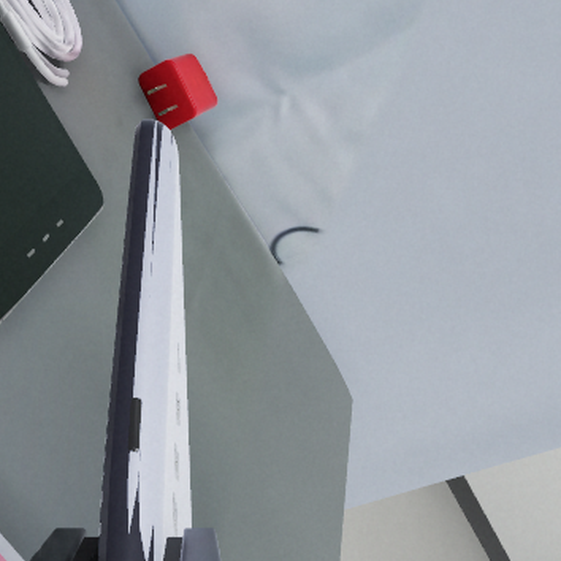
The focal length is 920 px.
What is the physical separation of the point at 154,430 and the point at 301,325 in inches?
21.13

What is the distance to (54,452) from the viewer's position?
1.108 ft

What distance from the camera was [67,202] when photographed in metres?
0.403

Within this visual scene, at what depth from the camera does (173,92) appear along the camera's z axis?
538 millimetres

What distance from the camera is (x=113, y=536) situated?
0.320 ft

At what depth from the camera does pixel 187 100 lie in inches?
21.15

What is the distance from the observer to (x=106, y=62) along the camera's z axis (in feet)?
1.683

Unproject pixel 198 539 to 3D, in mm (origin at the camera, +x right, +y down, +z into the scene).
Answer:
(-10, 31, 109)

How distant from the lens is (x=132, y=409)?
0.110 metres

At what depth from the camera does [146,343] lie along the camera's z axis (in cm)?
11.8

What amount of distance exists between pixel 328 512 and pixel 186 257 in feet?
0.601

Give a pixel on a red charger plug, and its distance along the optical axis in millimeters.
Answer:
[181,76], 535 millimeters

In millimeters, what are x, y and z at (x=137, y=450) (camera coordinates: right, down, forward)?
(-17, 20, 106)

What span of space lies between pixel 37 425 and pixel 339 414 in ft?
1.128
